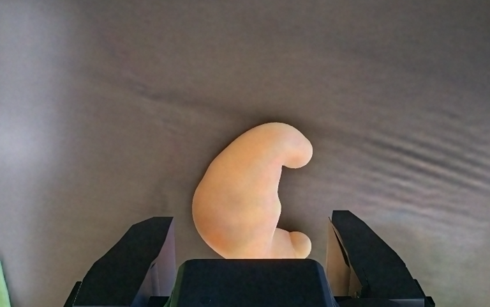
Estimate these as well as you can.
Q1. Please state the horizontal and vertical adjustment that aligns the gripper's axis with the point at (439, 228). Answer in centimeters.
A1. Go 8.3 cm right and 1.6 cm down.

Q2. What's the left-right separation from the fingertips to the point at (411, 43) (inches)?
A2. 2.3 in right.

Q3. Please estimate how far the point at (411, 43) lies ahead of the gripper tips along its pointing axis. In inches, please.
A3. 1.2 in ahead.

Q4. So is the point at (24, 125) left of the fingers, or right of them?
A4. For the point at (24, 125), it's left.

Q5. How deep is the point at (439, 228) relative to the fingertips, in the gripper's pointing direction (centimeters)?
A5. Something like 3.0 cm.

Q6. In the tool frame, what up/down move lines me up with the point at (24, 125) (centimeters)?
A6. Move the gripper 3.1 cm up.

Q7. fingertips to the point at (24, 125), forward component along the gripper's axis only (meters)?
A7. Around 0.029 m to go.

